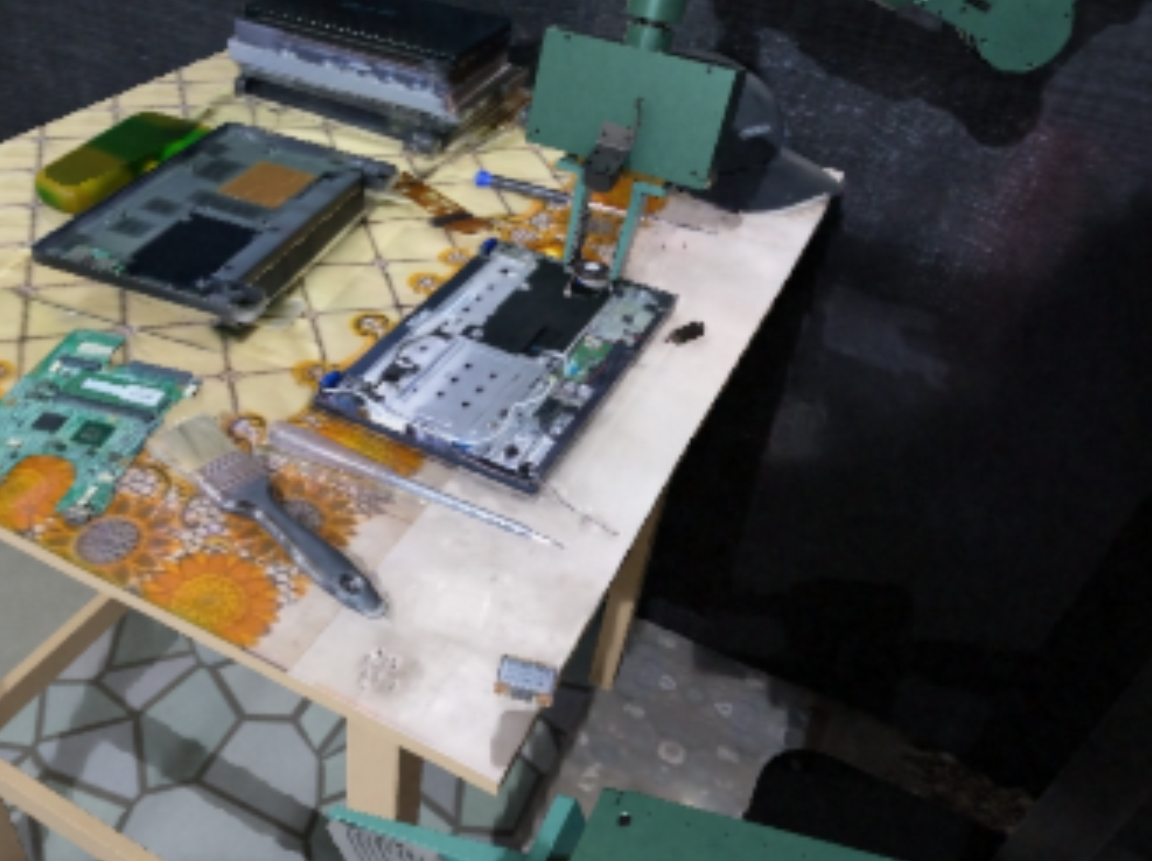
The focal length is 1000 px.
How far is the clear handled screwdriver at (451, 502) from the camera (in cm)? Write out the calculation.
True span ~ 20.7 cm
Opposite edges: (266, 429), (566, 548)
Span in the image = sqrt((566 - 266)**2 + (548 - 429)**2) = 323 px
Depth = focal length * true span / span in the image = 1000 * 20.7 / 323 = 64.1 cm
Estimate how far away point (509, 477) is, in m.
0.64
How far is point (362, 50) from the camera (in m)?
1.02
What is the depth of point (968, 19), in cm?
73.1
